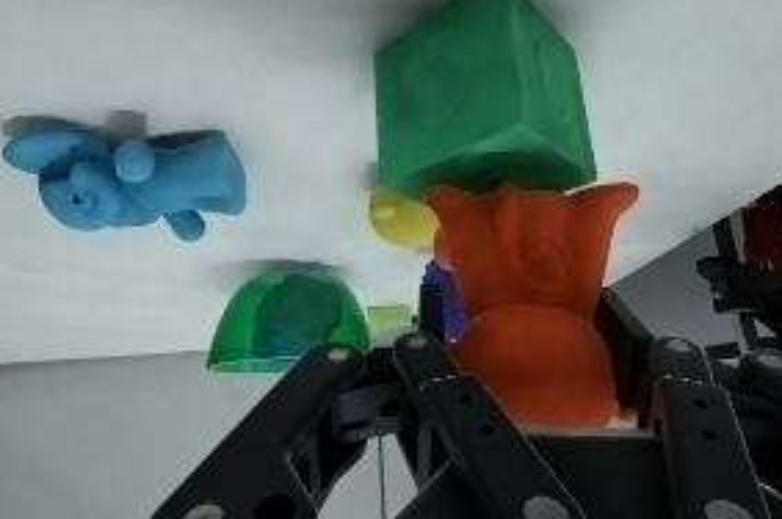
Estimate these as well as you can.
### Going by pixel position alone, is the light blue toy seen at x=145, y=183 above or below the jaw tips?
above

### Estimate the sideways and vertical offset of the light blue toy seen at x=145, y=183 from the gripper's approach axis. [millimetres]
153 mm left, 28 mm up

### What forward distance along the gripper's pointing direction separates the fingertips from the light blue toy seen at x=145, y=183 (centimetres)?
6.5 cm

